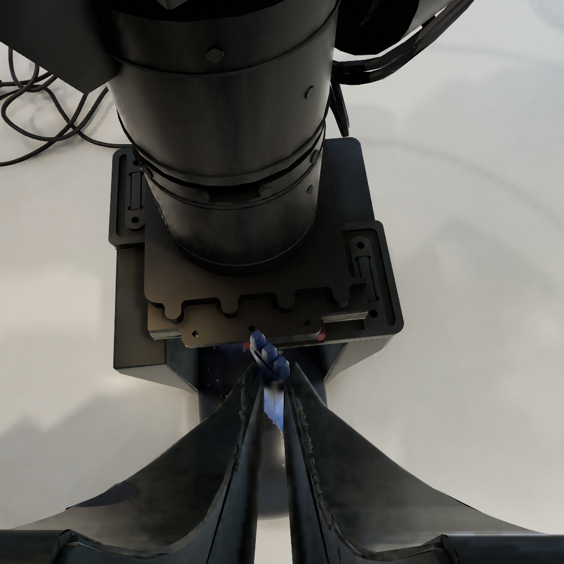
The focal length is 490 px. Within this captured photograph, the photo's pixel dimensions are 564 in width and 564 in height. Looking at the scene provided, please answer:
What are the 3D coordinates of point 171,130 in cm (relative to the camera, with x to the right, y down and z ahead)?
(-2.4, -3.4, 10.8)

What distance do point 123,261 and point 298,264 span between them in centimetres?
7.8

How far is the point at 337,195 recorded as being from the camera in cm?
21.8

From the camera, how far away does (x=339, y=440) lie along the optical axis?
7.6cm

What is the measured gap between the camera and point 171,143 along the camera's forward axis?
0.112 m

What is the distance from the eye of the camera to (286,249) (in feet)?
0.554

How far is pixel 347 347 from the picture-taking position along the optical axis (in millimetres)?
196

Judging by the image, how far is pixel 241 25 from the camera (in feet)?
0.275

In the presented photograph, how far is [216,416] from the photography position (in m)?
0.087

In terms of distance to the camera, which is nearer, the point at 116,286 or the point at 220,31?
the point at 220,31

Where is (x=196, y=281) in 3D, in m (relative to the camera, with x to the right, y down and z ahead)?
(-0.031, 0.000, 0.176)

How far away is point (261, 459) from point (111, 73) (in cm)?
9.3

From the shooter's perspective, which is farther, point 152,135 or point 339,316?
point 339,316

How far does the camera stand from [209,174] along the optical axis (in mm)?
120

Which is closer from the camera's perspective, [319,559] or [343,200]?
[319,559]

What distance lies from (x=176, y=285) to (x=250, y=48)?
0.335 ft

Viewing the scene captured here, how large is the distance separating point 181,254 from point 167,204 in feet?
0.123
